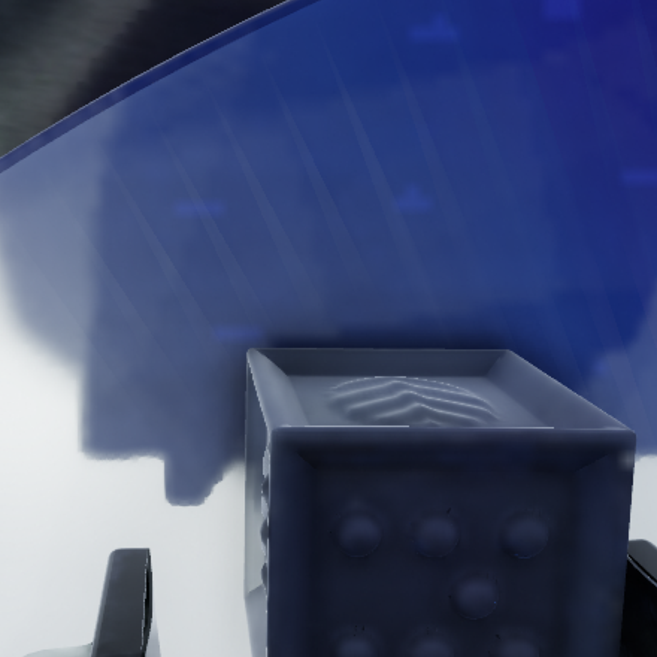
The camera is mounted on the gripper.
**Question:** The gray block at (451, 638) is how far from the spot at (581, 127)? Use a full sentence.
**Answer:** In the real scene, the spot at (581, 127) and the gray block at (451, 638) are separated by 100 mm, point to point.

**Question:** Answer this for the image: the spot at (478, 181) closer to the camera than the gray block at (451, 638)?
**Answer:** No.

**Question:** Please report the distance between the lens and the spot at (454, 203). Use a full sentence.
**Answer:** The z-distance from the camera to the spot at (454, 203) is 191 mm.

